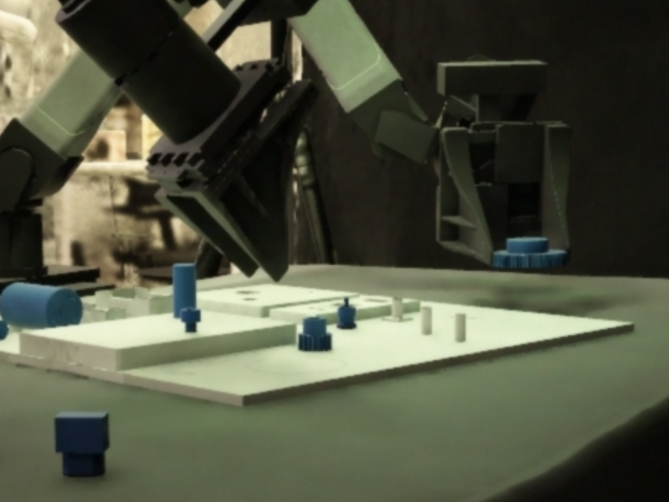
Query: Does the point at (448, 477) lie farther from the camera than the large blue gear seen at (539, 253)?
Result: No
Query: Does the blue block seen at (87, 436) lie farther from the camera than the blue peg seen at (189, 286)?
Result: No
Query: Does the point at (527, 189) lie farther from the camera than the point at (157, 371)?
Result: Yes
